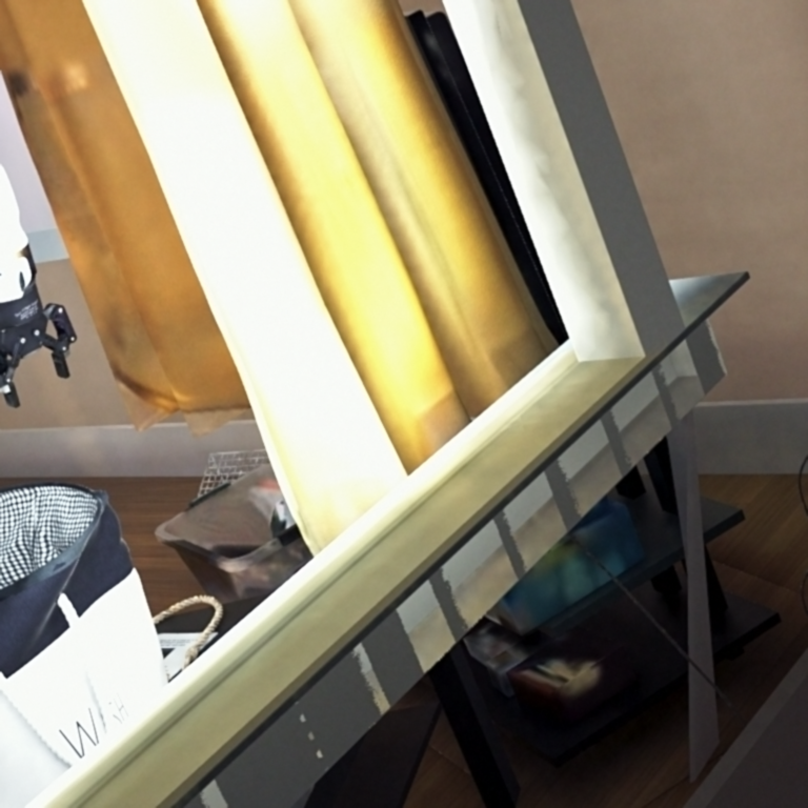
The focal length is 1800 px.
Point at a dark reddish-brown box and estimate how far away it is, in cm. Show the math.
Pixel: (557, 690)
Edge pixels: (524, 707), (620, 643)
Apparent size = √((620 - 524)² + (707 - 643)²) = 115 px
True size ≈ 19.9 cm
Distance = focal length × true size / apparent size = 1800 × 19.9 / 115 = 311.5 cm
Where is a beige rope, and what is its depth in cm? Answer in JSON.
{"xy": [219, 609], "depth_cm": 293.2}
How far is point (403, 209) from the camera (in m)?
2.399
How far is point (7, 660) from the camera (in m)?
2.104
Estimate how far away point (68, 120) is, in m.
4.000
